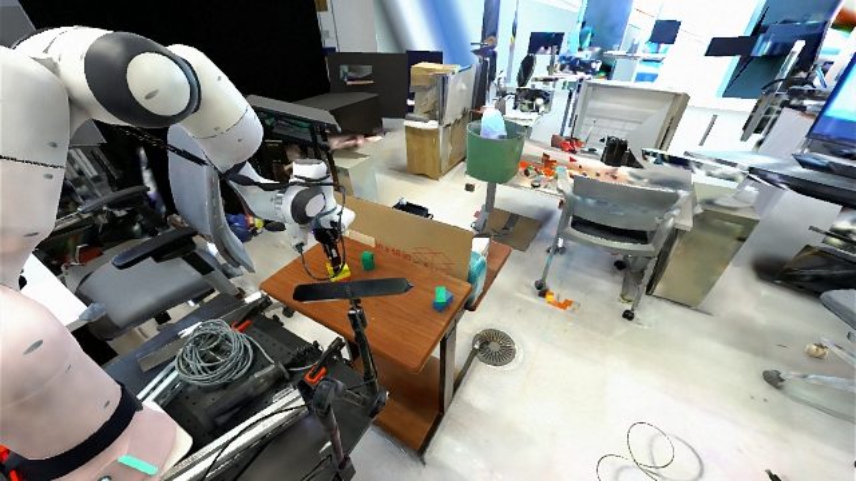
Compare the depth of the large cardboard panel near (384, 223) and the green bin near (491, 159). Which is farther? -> The green bin.
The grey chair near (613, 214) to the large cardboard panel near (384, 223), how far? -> About 1.20 m.
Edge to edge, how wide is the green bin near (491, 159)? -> About 0.32 m.
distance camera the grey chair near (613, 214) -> About 1.62 m.
